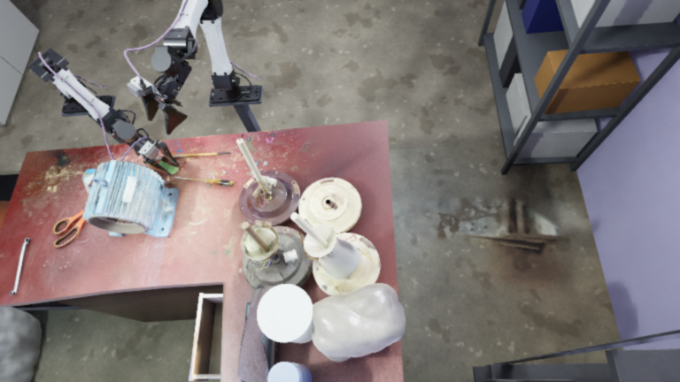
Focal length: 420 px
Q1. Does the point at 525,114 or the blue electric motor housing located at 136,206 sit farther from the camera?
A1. I think the point at 525,114.

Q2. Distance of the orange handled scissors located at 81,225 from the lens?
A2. That's 4.9 ft.

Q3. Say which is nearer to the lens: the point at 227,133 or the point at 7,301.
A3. Going with the point at 7,301.

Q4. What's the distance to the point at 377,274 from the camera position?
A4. Depth: 4.1 ft.

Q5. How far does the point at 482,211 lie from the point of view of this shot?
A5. I'd say 8.1 ft.

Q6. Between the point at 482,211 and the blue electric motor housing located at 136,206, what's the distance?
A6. Straight line: 6.1 ft.

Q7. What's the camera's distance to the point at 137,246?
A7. Around 4.8 ft.

